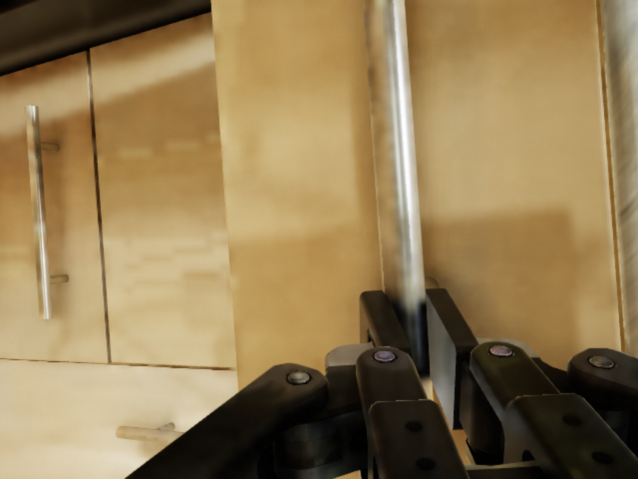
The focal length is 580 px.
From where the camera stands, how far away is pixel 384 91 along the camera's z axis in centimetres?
15.7

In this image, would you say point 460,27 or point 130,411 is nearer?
point 460,27

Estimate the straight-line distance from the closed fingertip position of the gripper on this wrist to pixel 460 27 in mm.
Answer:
89

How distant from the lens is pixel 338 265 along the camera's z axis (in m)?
0.196

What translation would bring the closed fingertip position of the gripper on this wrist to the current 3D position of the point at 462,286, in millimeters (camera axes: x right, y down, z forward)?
(19, -9, 10)

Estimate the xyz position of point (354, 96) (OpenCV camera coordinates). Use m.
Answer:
(0.012, -0.047, 0.192)

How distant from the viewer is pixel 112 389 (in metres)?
0.545

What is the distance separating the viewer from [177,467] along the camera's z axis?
91 millimetres

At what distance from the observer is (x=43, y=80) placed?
57.0cm

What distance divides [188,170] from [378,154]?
362 millimetres

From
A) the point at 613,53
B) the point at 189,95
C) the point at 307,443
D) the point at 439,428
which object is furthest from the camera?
the point at 189,95

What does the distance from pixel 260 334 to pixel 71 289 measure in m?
0.415

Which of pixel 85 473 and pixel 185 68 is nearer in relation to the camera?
pixel 185 68

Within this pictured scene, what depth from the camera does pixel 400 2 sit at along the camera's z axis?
158 millimetres

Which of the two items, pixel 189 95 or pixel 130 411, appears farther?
pixel 130 411

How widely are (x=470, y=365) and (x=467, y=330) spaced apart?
0.57 inches

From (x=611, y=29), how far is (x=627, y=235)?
0.374 feet

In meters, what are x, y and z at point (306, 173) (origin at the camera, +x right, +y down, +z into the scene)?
(-0.004, -0.023, 0.200)

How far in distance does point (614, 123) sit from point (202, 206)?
0.309m

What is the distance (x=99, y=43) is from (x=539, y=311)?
0.518 metres

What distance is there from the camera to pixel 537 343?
170 millimetres

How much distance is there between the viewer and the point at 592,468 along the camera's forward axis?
82mm

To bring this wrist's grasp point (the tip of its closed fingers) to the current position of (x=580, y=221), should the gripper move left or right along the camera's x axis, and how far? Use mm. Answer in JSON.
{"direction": "right", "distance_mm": 48}

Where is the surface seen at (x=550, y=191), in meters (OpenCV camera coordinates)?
(0.065, -0.014, 0.167)

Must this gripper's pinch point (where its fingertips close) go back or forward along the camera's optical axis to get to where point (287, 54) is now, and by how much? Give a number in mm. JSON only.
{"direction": "forward", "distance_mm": 34}

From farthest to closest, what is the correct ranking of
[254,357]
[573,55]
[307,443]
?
[254,357] → [573,55] → [307,443]

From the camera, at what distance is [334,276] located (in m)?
0.197
